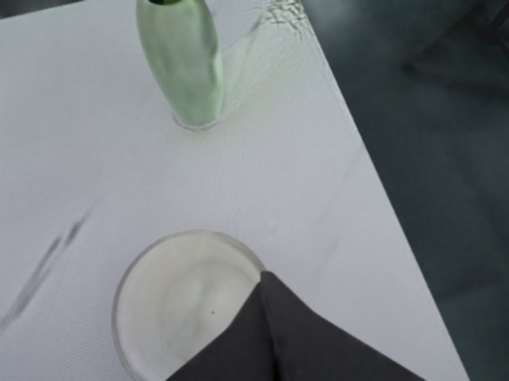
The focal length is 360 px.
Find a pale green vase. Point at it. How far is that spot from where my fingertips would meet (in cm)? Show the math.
Where the fingertips would meet: at (265, 297), depth ≈ 9.4 cm
Pale green vase: at (170, 54), depth ≈ 23.0 cm
Ahead = object depth − fingertip depth = 23.0 − 9.4 = 13.6 cm
Right of the fingertips ≈ -5.7 cm
Down from the fingertips ≈ -11.6 cm
Total distance = √(ahead² + right² + down²) = √(13.6² + (-5.7)² + (-11.6)²) = 18.8 cm
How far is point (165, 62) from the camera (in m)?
0.236
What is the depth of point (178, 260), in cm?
23.7
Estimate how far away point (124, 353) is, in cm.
17.8
